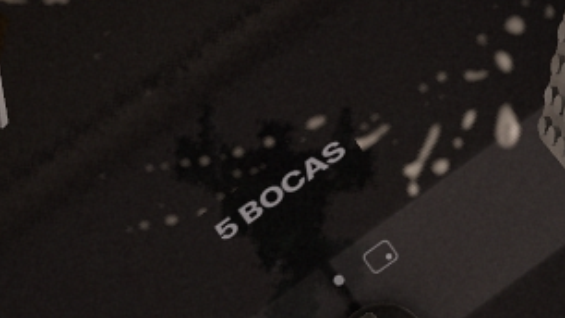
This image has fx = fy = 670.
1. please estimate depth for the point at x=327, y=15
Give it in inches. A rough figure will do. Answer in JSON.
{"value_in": 11}
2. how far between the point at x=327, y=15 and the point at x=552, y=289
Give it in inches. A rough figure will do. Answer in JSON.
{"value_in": 6}
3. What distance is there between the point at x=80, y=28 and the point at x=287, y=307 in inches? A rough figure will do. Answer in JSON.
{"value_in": 6}
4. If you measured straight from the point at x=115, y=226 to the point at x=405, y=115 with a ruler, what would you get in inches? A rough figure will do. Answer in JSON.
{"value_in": 5}
